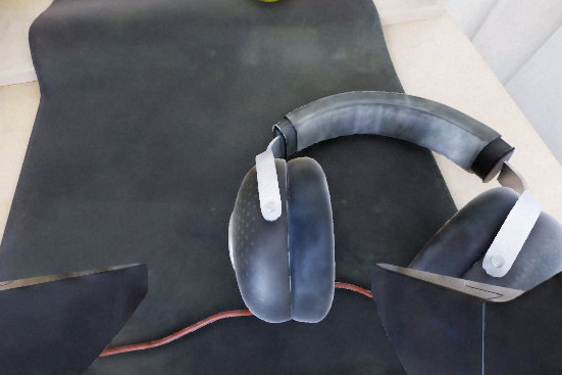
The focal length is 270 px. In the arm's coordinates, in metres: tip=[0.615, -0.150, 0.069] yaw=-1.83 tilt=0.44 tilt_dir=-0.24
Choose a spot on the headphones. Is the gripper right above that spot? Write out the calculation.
Headphones: pixel (503, 234)
Where the gripper would land: (271, 287)
Error right in the image: about 0.115 m
Error up in the image: about 0.024 m
Image right, in the arm's axes = (cos(yaw), sin(yaw)) = (cos(-1.83), sin(-1.83)) = (-0.256, -0.967)
Image up, in the arm's axes = (-sin(yaw), cos(yaw)) = (0.967, -0.256)
Move = error right * image right + error up * image up = 0.115 * (-0.256, -0.967) + 0.024 * (0.967, -0.256) = (-0.006, -0.117) m
New position = tip + move = (0.615, -0.150) + (-0.006, -0.117) = (0.609, -0.267) m
Distance to move = sqrt((-0.006)^2 + (-0.117)^2) = 0.117 m
Lined up (within 0.02 m)? 0.117 >= 0.02, so no
